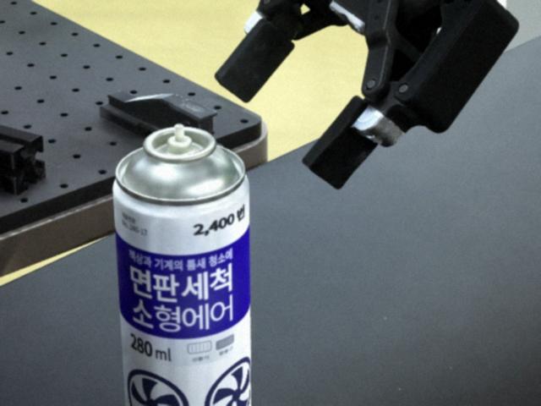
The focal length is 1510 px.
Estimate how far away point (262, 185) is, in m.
1.009
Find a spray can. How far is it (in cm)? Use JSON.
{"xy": [174, 177], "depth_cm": 64.8}
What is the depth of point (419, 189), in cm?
100.5
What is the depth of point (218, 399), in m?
0.696
